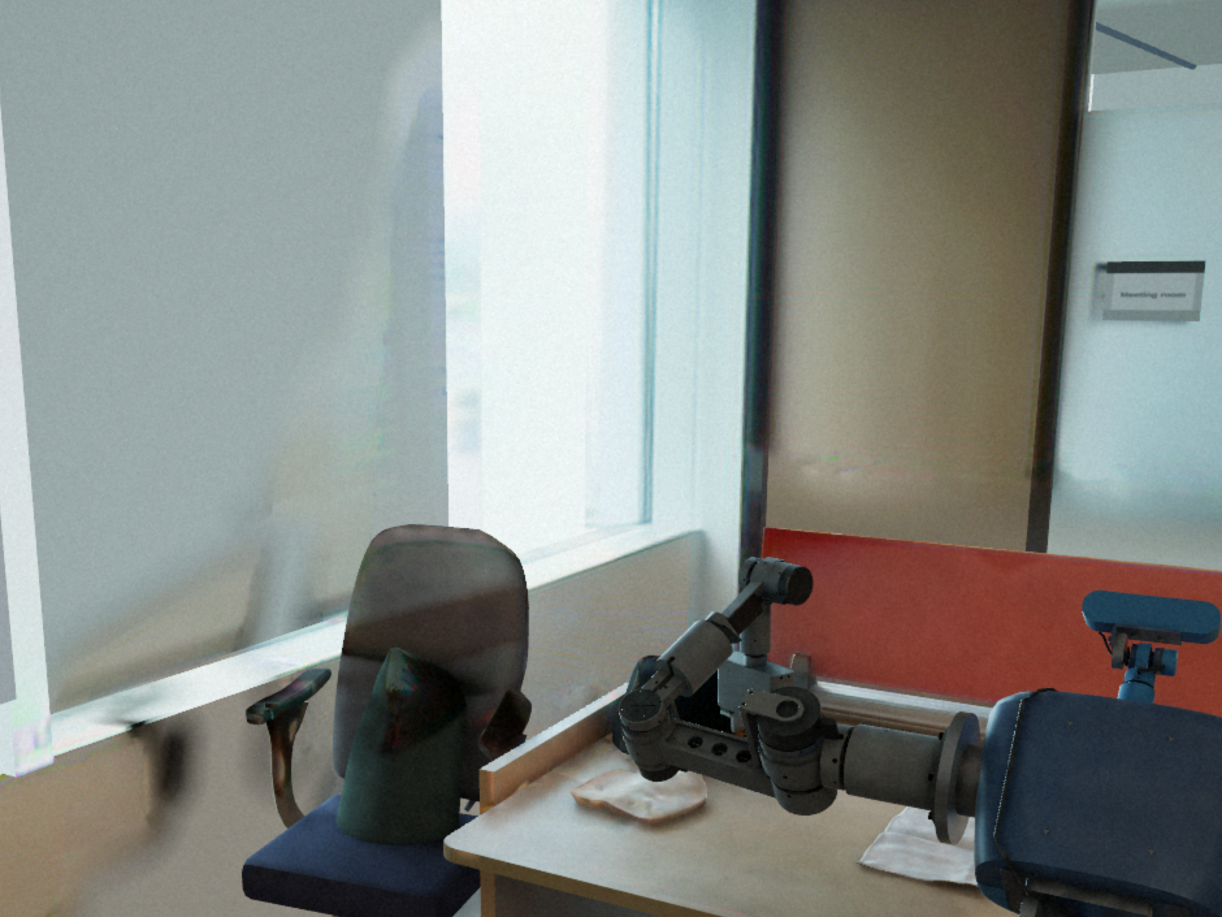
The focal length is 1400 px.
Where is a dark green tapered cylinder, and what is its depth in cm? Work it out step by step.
Location: (388, 748)
Opposite edges: (392, 845), (429, 660)
Apparent size = sqrt((429 - 392)**2 + (845 - 660)**2) = 189 px
Actual size ~ 37.3 cm
Depth = focal length * actual size / apparent size = 1400 * 37.3 / 189 = 276.3 cm
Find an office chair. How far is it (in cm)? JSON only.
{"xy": [391, 890], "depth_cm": 256.1}
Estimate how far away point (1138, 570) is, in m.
2.54
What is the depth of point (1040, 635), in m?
2.65
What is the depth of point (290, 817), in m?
2.90
